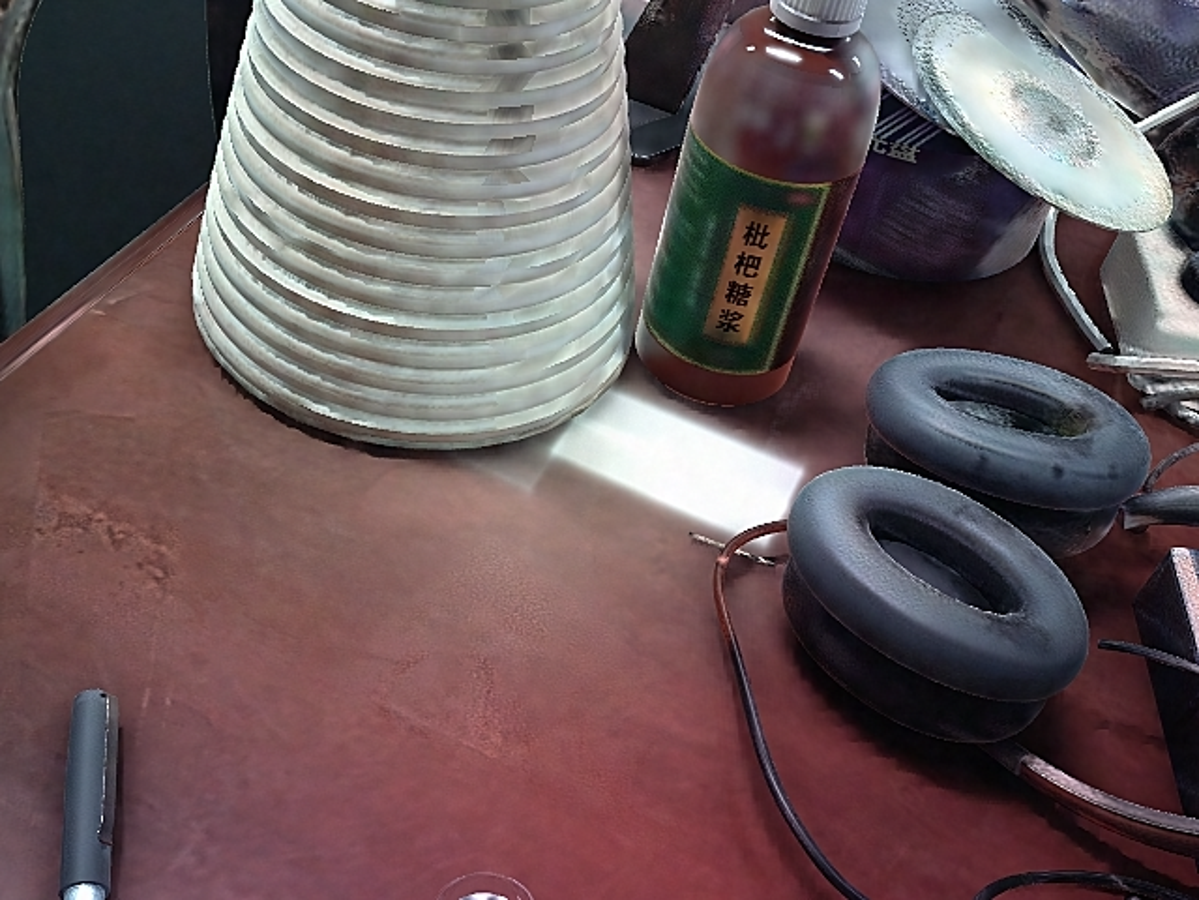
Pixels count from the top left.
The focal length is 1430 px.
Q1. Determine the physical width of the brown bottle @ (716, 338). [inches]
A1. 2.3 in wide.

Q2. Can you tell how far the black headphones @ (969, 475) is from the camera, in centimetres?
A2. The black headphones @ (969, 475) sits about 46.0 cm away.

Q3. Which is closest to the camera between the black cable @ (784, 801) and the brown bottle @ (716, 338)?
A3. the black cable

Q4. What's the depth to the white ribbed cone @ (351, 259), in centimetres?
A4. 44.7 cm, roughly.

